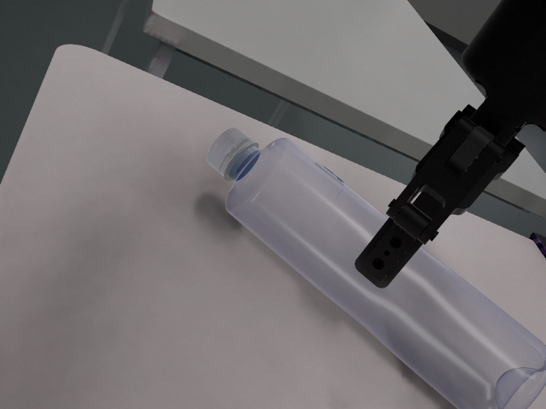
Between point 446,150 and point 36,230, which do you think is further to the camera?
point 36,230

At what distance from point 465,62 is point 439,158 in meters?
0.06

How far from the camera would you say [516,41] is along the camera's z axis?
30.9 cm

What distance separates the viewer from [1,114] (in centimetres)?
170.6

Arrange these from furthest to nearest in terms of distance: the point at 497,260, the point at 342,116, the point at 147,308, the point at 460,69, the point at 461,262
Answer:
the point at 460,69 > the point at 342,116 > the point at 497,260 > the point at 461,262 > the point at 147,308

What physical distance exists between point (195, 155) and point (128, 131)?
5.2cm

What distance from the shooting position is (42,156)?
386 mm

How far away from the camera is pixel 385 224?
345mm

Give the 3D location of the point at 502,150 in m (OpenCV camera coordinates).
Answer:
(0.103, -0.024, 0.293)

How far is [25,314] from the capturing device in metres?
0.29

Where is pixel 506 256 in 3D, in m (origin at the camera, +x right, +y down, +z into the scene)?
(0.224, 0.050, 0.628)

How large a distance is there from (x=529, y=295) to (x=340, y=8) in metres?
0.67

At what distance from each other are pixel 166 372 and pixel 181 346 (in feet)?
0.07

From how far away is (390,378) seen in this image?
1.278 ft

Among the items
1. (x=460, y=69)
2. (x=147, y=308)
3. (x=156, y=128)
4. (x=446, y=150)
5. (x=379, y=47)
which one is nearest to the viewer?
(x=446, y=150)

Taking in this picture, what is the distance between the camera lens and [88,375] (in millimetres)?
284

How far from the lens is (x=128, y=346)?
0.31 meters

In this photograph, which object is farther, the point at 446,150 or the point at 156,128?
the point at 156,128

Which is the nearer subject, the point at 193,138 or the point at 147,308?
the point at 147,308

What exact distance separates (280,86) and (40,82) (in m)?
1.41

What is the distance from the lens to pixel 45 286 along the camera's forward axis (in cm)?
31.0

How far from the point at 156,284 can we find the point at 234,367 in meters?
0.06

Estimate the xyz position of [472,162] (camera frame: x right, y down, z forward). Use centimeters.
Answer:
(9.1, -1.9, 29.7)
